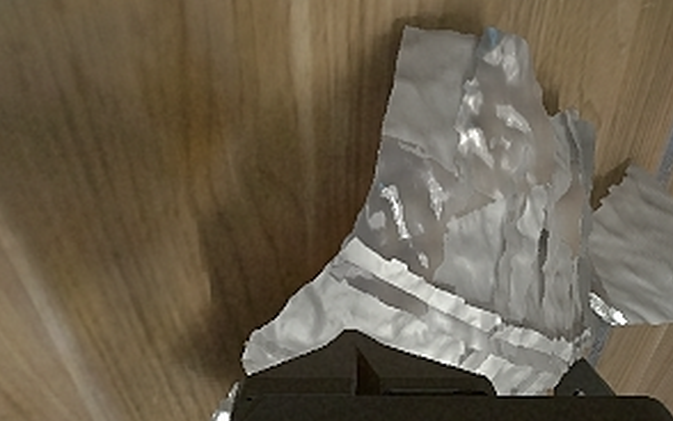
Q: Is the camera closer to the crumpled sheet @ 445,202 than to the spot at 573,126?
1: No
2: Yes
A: 2: Yes
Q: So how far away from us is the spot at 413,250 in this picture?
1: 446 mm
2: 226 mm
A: 2: 226 mm
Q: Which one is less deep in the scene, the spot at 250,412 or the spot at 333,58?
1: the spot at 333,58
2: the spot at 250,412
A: 2: the spot at 250,412
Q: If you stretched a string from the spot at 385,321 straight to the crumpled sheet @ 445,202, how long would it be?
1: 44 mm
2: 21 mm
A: 1: 44 mm
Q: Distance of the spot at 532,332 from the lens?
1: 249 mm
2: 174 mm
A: 1: 249 mm
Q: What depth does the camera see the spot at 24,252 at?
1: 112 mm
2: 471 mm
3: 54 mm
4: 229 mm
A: 4: 229 mm
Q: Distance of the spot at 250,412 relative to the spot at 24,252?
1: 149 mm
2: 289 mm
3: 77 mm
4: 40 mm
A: 1: 149 mm
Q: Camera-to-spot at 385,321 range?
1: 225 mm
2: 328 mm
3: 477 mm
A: 1: 225 mm
